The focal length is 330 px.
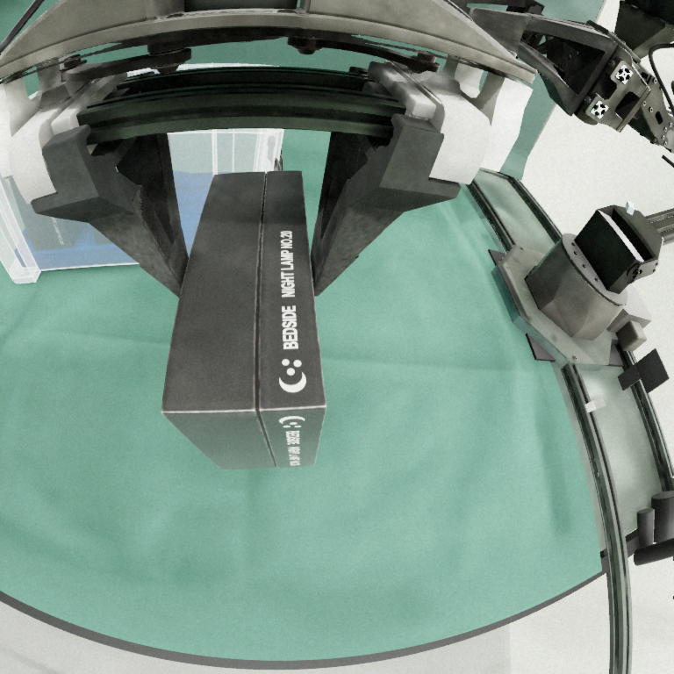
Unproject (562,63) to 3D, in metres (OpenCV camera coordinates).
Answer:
(0.169, -0.205, 0.146)

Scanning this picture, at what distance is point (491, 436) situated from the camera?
26.5 centimetres

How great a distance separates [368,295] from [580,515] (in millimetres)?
316

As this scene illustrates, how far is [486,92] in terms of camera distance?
0.224ft

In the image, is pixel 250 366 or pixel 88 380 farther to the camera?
pixel 88 380

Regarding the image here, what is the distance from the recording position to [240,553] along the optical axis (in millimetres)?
177

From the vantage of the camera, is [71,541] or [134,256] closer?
[134,256]

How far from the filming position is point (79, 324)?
0.238 meters

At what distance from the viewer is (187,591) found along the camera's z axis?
0.152m

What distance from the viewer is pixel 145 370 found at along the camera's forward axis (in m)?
0.232

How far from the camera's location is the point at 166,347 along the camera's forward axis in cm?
24.8

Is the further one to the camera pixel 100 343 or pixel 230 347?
pixel 100 343

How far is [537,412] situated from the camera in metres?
0.290

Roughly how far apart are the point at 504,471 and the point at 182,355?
269 millimetres

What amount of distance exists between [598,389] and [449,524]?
292 mm

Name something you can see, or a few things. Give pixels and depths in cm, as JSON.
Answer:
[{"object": "grey box", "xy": [228, 338], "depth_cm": 10.7}]

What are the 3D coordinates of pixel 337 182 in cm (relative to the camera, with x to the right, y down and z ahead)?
(0.0, -5.8, 11.7)

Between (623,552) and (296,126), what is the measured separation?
0.430 m
